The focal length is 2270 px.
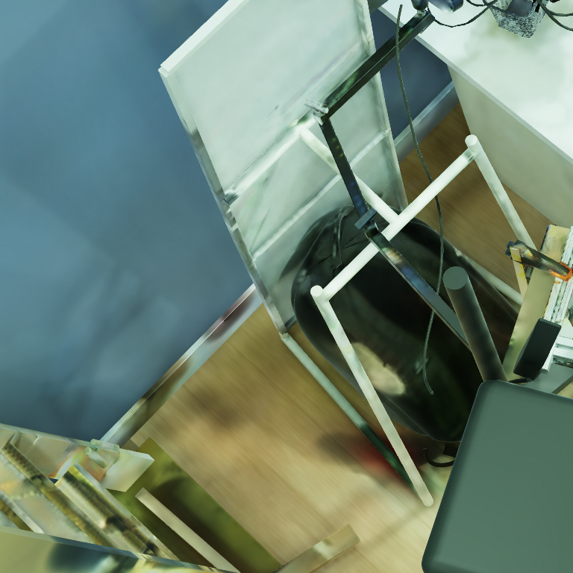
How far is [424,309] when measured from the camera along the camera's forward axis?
177.46 inches

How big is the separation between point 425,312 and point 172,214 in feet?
1.771

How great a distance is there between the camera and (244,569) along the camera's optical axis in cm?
472.7

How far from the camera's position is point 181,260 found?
458.4 centimetres

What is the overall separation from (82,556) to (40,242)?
58.3 cm

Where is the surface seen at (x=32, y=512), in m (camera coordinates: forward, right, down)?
(4.282, -0.479, 0.427)

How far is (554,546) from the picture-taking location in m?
3.585

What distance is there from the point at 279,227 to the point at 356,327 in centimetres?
26.7

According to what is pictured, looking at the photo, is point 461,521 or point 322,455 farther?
point 322,455

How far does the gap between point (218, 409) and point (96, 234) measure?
737 mm

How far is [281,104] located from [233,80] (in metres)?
0.261

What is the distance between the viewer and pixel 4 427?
4.308 metres

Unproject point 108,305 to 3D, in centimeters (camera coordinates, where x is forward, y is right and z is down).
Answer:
(448.3, -35.2, 3.8)

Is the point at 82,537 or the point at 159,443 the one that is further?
the point at 159,443

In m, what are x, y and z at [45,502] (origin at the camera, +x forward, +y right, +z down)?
(4.285, -0.454, 0.408)

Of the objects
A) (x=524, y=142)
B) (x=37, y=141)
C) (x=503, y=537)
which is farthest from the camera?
(x=524, y=142)

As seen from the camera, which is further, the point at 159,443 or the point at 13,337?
the point at 159,443

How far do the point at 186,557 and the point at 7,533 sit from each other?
1.026m

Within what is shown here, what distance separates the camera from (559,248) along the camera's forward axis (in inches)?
157.82

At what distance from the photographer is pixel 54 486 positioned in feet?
14.089

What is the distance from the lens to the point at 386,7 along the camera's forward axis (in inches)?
169.94

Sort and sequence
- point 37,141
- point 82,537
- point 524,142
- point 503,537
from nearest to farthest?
point 503,537, point 37,141, point 82,537, point 524,142

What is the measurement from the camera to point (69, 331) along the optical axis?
4.434 meters
